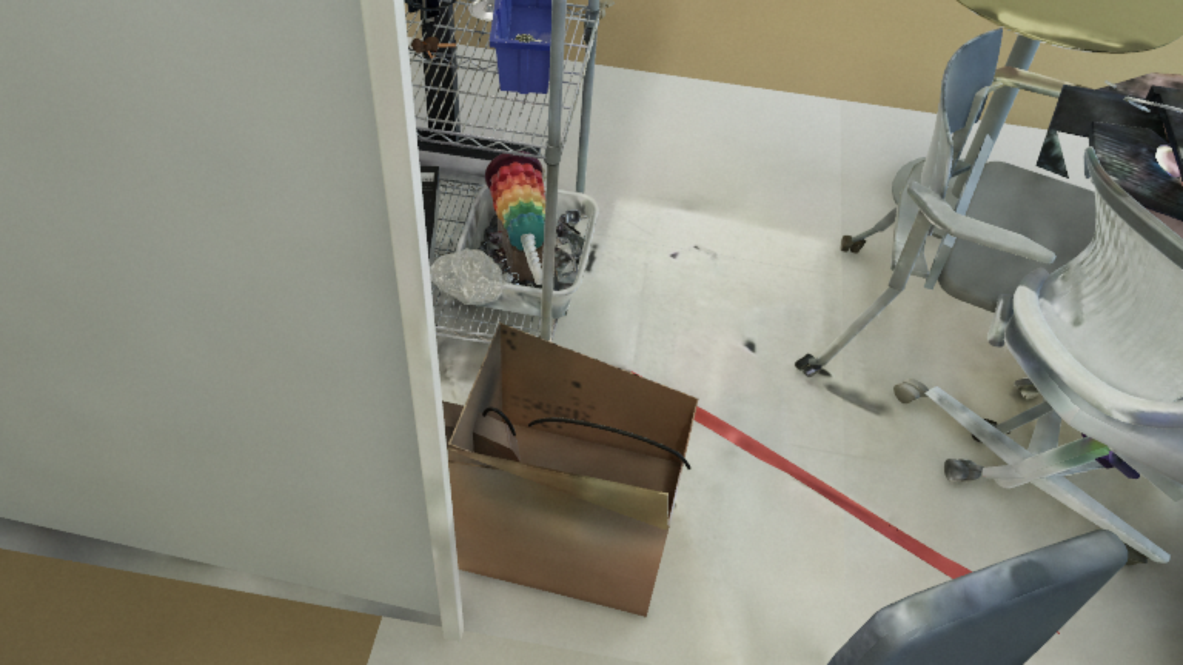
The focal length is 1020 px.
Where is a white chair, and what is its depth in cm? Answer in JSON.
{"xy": [1089, 316], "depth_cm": 195.6}
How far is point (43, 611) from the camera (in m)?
2.052
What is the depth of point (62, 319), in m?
1.591
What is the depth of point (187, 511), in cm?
198.8
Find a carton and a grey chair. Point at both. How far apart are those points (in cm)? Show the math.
Carton: pixel (570, 444), depth: about 222.0 cm
Grey chair: pixel (1018, 211), depth: about 238.8 cm
Gap across the image: about 117.0 cm
Depth gap = 238.8 - 222.0 = 16.8 cm
Straight-line distance = sqrt(gap across the image^2 + depth gap^2) = sqrt(117.0^2 + 16.8^2) = 118.2 cm
